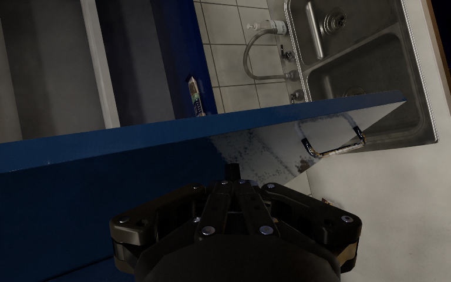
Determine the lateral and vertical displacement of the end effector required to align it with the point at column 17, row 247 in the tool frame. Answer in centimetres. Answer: The alignment correction needed for the point at column 17, row 247 in the gripper frame is 20.9 cm to the left and 8.1 cm down.
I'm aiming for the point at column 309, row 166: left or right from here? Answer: Right, as far as I can tell.
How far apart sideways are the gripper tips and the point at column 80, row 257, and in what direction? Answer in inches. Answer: 9.6 in to the left, roughly.
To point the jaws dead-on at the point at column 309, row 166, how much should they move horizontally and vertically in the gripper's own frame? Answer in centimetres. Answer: It's 16.1 cm to the right and 9.5 cm down.
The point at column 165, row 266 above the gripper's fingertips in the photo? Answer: No.
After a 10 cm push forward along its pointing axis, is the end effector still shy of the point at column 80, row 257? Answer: Yes
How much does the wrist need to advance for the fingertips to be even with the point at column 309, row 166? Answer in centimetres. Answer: That'd be 26.0 cm.
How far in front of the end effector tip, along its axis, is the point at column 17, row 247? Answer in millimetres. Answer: Still 11 mm.
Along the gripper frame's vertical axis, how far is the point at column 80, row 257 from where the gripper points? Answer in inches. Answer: Move the gripper 8.2 in down.
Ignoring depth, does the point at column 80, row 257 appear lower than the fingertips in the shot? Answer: Yes.
